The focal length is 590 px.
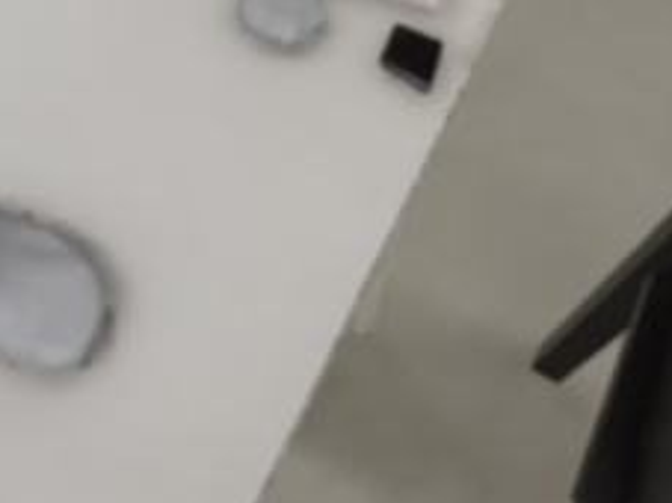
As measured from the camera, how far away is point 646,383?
0.133 metres

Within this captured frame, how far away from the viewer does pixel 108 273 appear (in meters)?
0.192

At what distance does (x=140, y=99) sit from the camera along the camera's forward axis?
0.227 metres

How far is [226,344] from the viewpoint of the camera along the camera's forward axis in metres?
0.181

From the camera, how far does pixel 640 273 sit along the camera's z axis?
604mm

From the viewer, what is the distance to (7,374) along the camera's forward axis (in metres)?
0.176

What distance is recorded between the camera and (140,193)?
207 mm

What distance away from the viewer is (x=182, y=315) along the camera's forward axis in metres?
0.186

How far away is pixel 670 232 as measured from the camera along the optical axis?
54.5 cm
